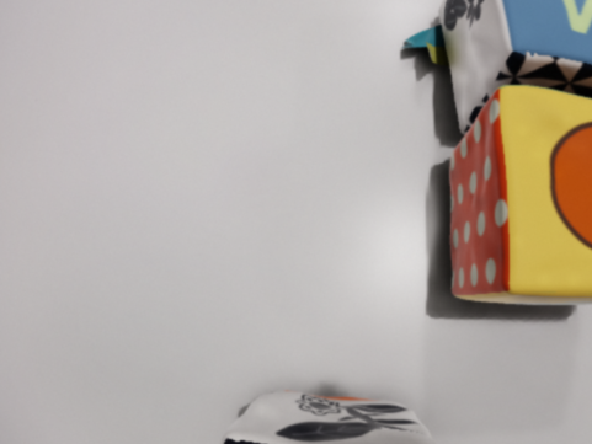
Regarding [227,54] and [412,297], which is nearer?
[412,297]

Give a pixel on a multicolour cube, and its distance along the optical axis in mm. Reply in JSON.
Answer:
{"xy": [524, 182], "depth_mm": 119}

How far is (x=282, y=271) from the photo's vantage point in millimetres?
202

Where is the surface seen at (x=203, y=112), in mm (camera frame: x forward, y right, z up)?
(223, -52, 60)

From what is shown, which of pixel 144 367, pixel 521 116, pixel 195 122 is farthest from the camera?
pixel 195 122

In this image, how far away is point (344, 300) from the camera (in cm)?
19.6

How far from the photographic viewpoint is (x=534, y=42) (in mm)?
125

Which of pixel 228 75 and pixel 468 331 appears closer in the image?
pixel 468 331

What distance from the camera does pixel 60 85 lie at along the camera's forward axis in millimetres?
242

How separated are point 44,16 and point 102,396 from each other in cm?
27.3

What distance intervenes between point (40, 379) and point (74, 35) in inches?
8.89

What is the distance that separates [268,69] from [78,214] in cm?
13.6

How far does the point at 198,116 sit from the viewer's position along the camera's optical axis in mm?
223

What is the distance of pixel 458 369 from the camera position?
18.3cm

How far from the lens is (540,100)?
0.12m

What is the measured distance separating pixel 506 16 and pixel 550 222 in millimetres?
79

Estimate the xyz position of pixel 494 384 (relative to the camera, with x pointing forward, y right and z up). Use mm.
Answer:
(179, 96, -80)

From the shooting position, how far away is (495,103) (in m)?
0.13
